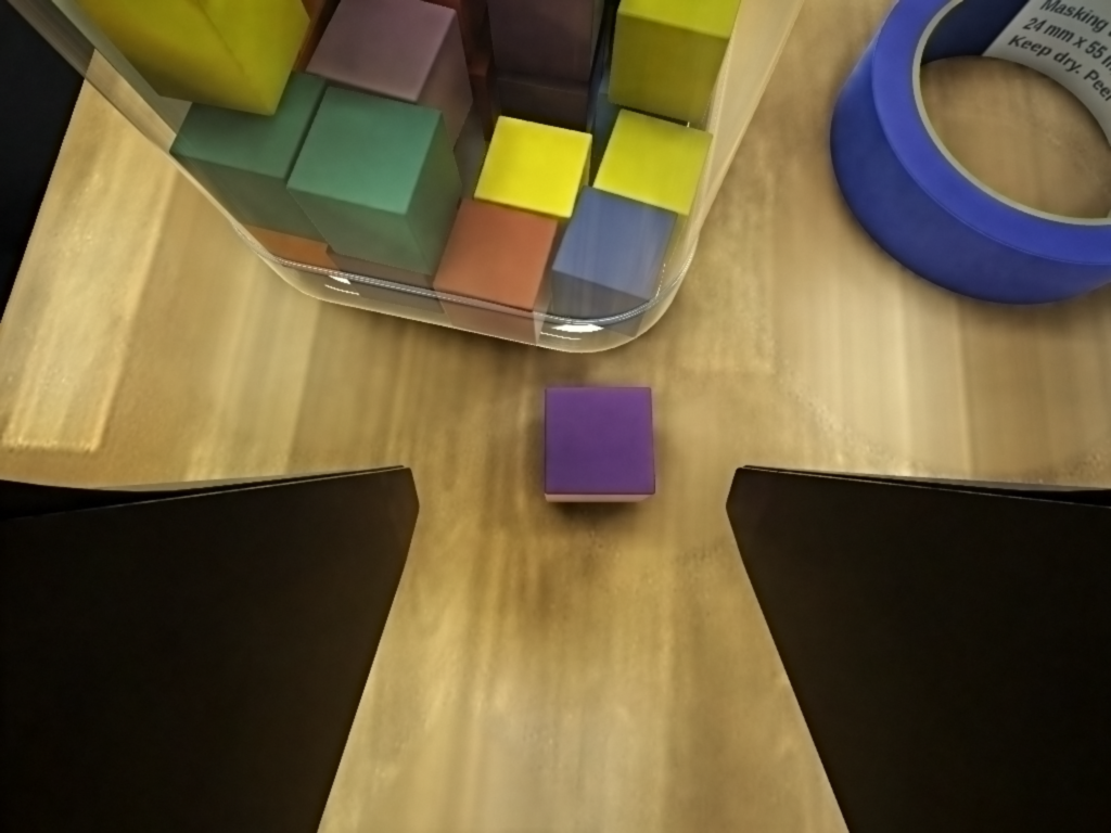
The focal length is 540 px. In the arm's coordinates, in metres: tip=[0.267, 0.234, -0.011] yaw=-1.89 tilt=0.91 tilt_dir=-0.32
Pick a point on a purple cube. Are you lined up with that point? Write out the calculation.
Purple cube: at (583, 433)
Spot straight below the gripper: (571, 492)
Offset right in the picture ≈ 0.003 m
Offset up in the picture ≈ 0.014 m
Picture right, in the arm's axes = (cos(yaw), sin(yaw)) = (cos(-1.89), sin(-1.89)) = (-0.314, -0.949)
Picture up, in the arm's axes = (-sin(yaw), cos(yaw)) = (0.949, -0.314)
Move = offset right × picture right + offset up × picture up = 0.003 × (-0.314, -0.949) + 0.014 × (0.949, -0.314) = (0.012, -0.007) m
Goal = tip + move = (0.267, 0.234) + (0.012, -0.007) = (0.279, 0.227) m
Distance to move = √(0.012² + (-0.007)²) = 0.014 m
Lined up (within 0.02 m)? 0.014 < 0.02, so yes
